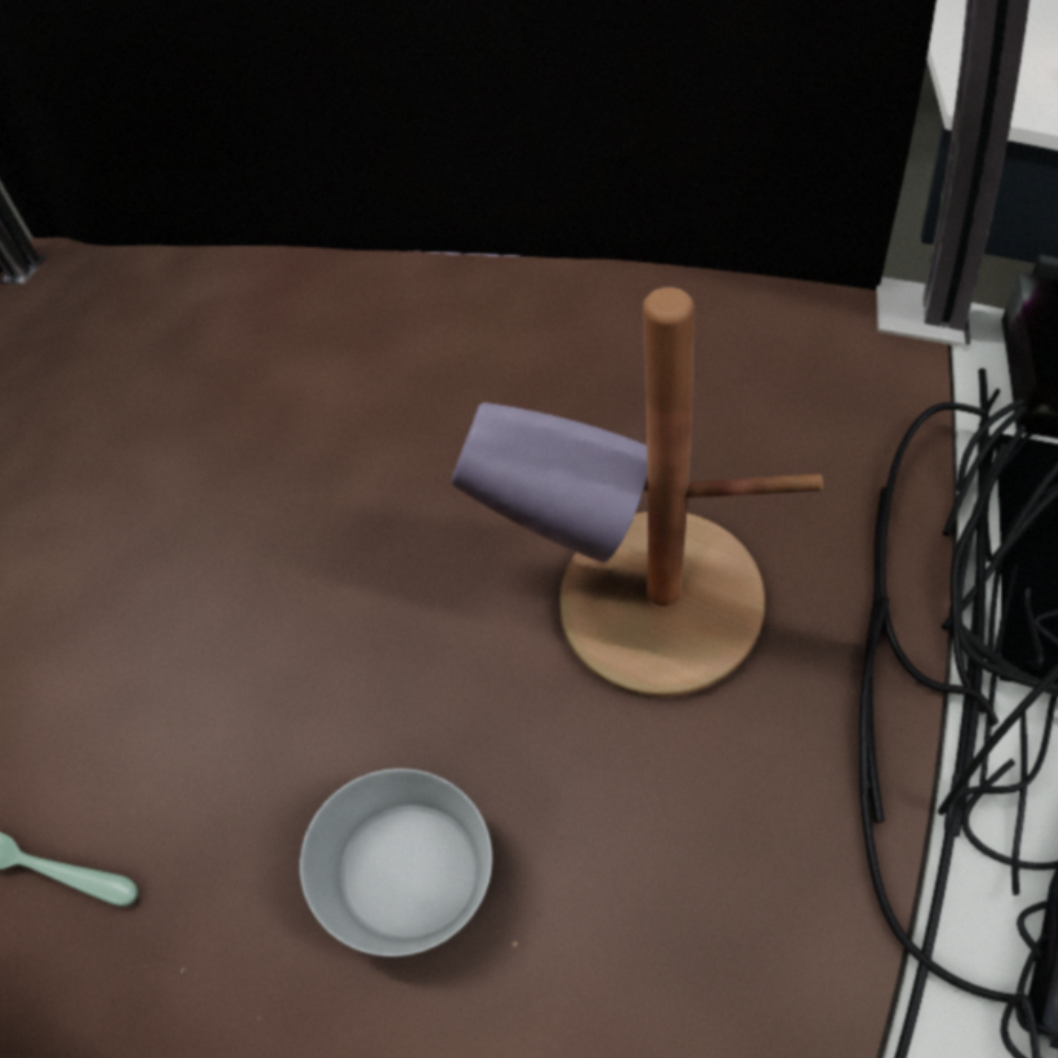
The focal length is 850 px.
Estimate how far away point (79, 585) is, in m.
0.71
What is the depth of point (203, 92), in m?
0.79
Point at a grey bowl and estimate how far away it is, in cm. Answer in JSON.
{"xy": [357, 871], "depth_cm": 50.7}
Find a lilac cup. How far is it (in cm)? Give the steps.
Location: (495, 467)
Edges: (465, 443), (637, 508)
Size in pixels = sqrt((637 - 465)^2 + (508 - 443)^2) = 184 px
Actual size: about 10.6 cm
Distance = focal length * actual size / size in pixels = 850 * 10.6 / 184 = 49.0 cm
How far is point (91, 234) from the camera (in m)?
1.04
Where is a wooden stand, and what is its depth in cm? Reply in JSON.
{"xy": [691, 599], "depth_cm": 56.6}
